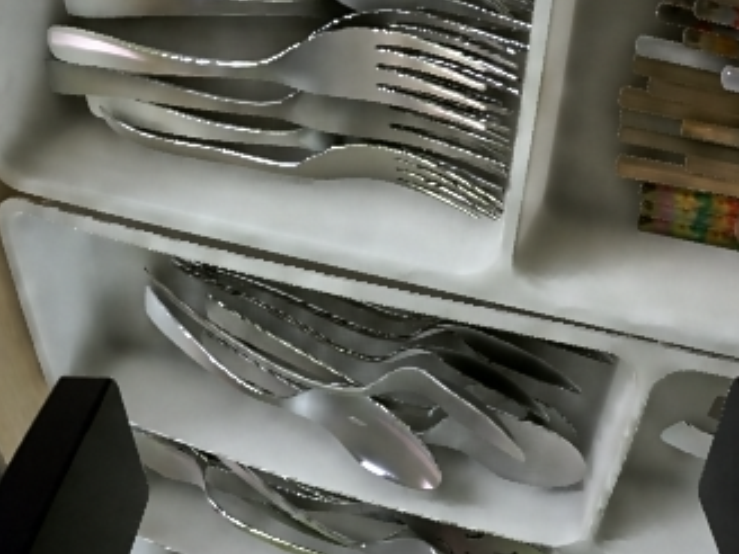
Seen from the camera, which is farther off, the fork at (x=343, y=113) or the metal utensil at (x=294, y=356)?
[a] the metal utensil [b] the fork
[a]
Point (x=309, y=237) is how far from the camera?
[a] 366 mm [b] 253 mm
[b]
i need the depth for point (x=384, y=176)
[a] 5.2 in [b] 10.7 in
[b]
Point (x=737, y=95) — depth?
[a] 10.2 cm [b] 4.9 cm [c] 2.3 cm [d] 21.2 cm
[d]
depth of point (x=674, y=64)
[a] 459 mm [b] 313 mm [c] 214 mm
[c]
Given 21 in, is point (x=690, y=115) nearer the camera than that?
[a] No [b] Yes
[b]
